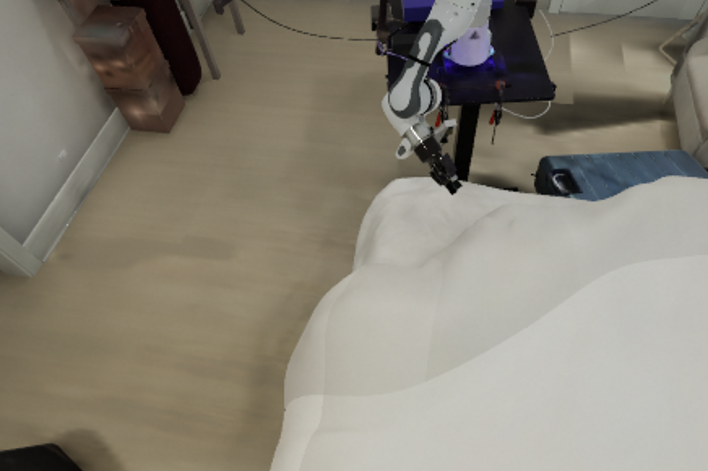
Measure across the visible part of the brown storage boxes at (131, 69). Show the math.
True span ≈ 34.4 cm
Edges: (105, 86), (161, 52)
Span in pixels = √((161 − 105)² + (86 − 52)²) = 66 px
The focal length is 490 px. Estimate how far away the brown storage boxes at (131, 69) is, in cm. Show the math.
Depth = focal length × true span ÷ span in pixels = 490 × 34.4 ÷ 66 = 255.4 cm
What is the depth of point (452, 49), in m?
1.78
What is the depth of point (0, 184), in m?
2.11
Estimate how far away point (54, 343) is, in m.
2.14
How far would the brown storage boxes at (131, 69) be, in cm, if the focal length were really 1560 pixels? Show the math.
Depth = focal length × true span ÷ span in pixels = 1560 × 34.4 ÷ 66 = 813.1 cm
